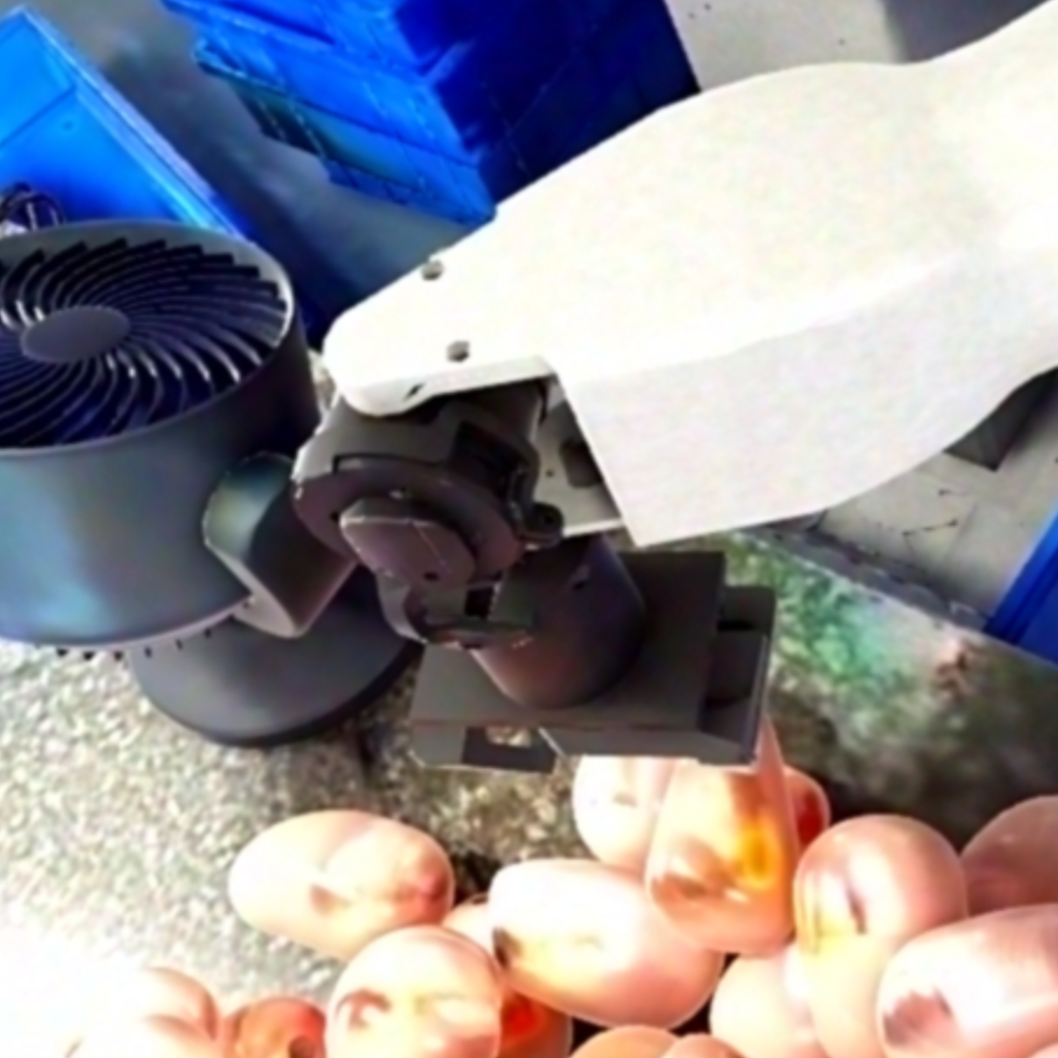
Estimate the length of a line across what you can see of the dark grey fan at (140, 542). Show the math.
Physical size ~ 27.3 cm
Endpoints: (28, 231), (213, 742)
Size in pixels = sqrt((213 - 28)**2 + (742 - 231)**2) = 543 px
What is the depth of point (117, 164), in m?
2.210
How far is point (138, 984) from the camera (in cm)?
76.6
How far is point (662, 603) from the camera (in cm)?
62.1
